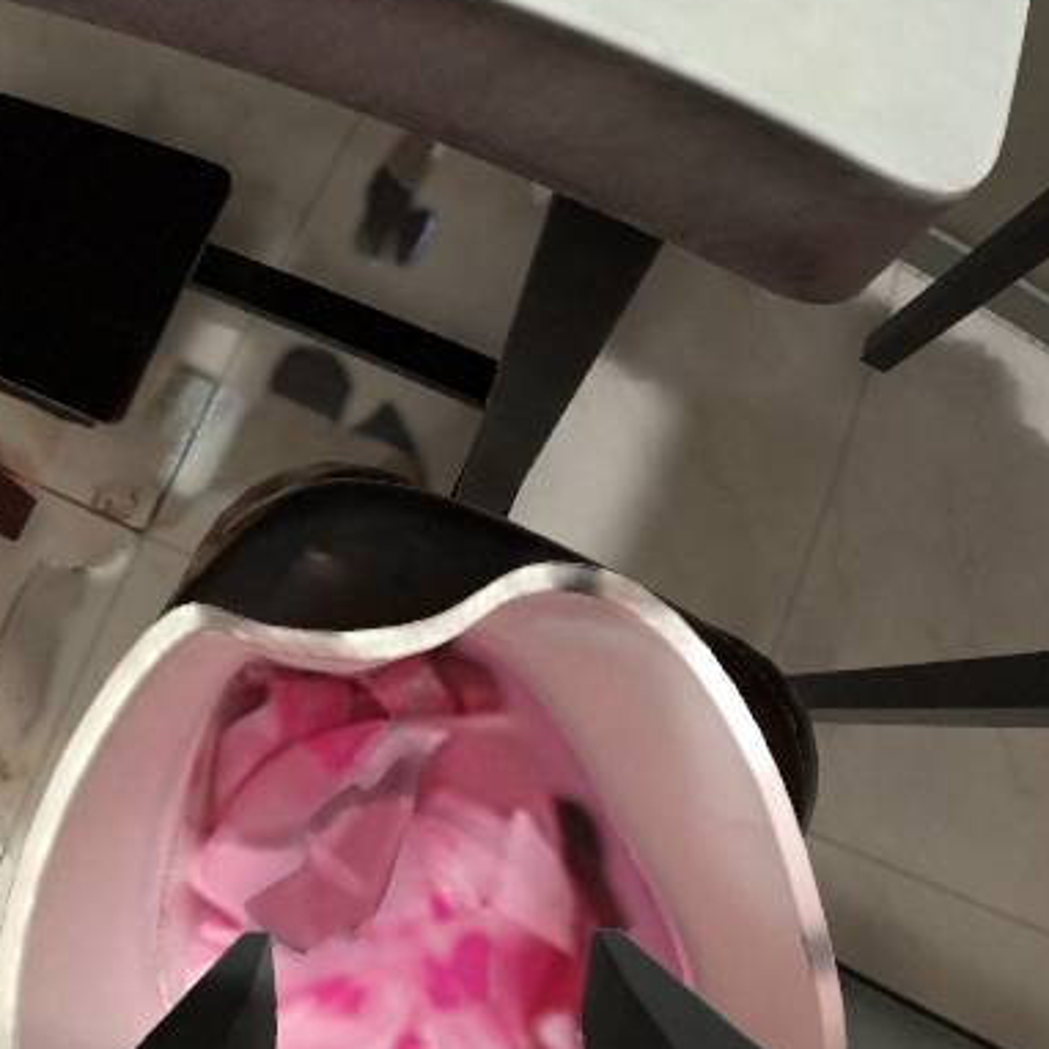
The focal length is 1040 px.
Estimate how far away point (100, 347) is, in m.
0.84
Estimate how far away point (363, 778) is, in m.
0.32
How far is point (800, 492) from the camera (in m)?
0.91
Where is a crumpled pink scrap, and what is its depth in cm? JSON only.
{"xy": [339, 827], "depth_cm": 30.6}
